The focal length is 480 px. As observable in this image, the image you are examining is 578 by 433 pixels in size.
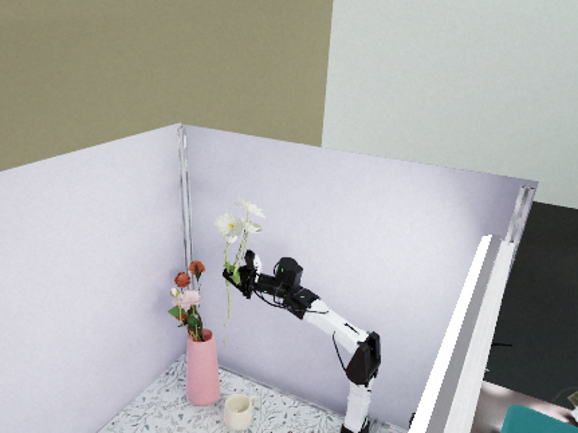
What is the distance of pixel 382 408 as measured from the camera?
5.397 ft

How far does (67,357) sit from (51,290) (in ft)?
0.776

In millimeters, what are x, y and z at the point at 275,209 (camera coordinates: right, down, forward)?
(-44, -20, 1562)

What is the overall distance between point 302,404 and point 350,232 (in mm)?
691

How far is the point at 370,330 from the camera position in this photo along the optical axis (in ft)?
5.105

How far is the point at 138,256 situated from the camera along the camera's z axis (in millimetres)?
1553

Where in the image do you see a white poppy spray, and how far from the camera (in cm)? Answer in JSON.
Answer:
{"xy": [224, 221], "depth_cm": 136.6}

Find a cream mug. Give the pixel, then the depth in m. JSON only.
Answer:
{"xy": [242, 416], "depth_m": 1.549}

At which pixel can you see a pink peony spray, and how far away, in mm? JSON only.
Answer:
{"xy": [181, 306], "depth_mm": 1556}

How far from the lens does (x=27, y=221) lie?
1.150 meters

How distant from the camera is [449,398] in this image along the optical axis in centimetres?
66.6

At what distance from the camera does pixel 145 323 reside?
165.8cm

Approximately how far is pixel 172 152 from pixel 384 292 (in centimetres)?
82.2

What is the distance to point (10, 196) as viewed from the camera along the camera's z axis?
1097mm

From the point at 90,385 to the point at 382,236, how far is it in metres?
1.025

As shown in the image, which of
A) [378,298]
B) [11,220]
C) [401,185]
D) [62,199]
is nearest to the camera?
[11,220]

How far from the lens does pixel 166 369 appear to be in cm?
183.3

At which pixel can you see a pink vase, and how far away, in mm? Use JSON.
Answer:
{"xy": [200, 363], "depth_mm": 1594}

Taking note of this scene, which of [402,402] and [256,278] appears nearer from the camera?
[256,278]

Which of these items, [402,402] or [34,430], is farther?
[402,402]

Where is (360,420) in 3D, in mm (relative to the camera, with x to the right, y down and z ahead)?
(209, 597, 1382)
